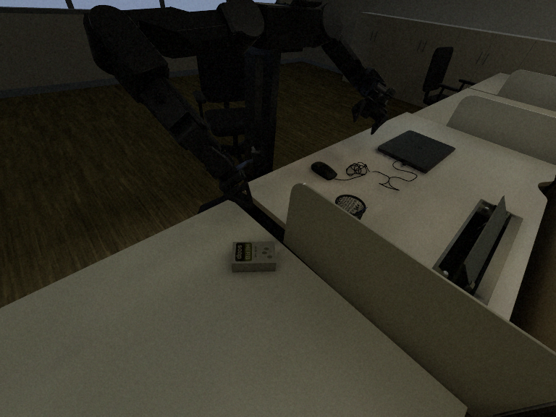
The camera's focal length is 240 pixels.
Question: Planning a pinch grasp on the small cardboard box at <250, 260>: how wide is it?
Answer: 0.081 m

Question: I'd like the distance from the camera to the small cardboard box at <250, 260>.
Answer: 0.627 m

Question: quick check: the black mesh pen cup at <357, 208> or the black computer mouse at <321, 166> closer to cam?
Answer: the black mesh pen cup

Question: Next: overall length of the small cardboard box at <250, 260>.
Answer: 0.116 m

